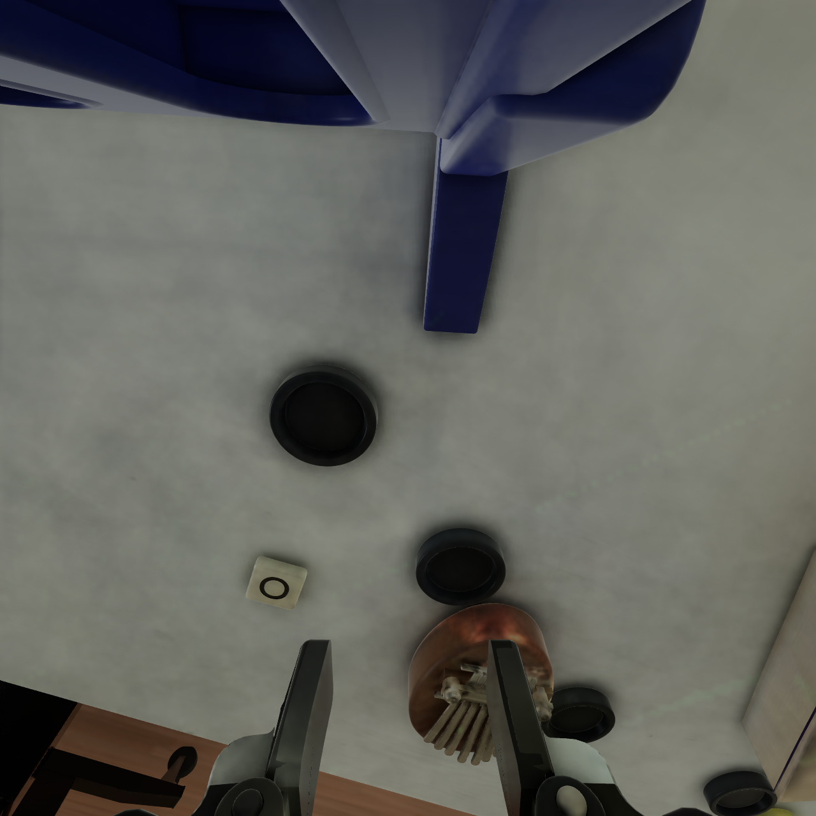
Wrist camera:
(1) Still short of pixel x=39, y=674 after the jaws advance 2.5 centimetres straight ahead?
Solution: yes
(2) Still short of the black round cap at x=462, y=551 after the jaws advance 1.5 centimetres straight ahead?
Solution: yes
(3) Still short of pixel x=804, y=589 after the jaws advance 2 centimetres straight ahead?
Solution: yes
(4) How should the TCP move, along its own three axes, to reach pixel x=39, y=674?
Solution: 6.4 inches left, then 2.6 inches down, then 2.2 inches forward
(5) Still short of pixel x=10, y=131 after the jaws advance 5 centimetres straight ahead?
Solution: no
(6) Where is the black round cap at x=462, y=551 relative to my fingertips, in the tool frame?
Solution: 0.7 inches right, then 0.4 inches up, then 1.4 inches forward
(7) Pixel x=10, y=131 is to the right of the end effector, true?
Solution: no
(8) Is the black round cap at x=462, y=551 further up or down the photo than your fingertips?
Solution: up
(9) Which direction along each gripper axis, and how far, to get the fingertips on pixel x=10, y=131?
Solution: 3.8 inches left, then 5.3 inches up, then 0.8 inches forward
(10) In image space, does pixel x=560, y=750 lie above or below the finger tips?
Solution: below
